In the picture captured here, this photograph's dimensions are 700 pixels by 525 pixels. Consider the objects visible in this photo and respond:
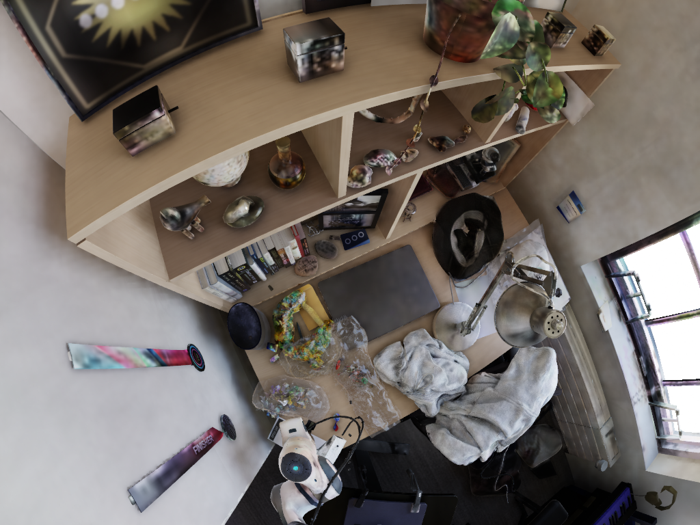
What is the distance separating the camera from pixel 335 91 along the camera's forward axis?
0.357 m

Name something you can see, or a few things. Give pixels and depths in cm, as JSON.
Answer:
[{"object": "black cylinder speaker", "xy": [252, 320], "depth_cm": 86.1}, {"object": "bag", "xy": [316, 405], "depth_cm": 90.5}, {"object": "grey cloth", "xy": [419, 355], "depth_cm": 93.2}, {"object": "box", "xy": [136, 123], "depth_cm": 27.5}, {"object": "potted plant", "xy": [501, 32], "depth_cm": 23.8}, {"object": "silver desk lamp", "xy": [523, 314], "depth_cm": 54.5}]

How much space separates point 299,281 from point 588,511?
227.5cm

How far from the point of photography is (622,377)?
1.016 metres

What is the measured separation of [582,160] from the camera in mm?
920

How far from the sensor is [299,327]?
1.007 metres

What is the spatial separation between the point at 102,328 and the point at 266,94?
46.9 cm

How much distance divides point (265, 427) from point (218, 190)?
877 millimetres

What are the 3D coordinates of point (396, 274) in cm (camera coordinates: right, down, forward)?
(15.8, 4.1, 106.7)

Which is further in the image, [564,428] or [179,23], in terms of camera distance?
[564,428]

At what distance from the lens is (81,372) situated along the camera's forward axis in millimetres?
322

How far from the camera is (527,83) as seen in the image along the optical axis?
347 millimetres

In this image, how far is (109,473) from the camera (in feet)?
0.873

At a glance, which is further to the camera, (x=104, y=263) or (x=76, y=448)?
(x=104, y=263)

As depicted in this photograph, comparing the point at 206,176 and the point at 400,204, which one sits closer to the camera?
the point at 206,176

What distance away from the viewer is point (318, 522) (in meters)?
0.845

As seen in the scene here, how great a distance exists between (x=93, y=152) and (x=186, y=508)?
0.580 meters

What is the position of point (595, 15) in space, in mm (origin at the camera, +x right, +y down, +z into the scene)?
(771, -777, 549)
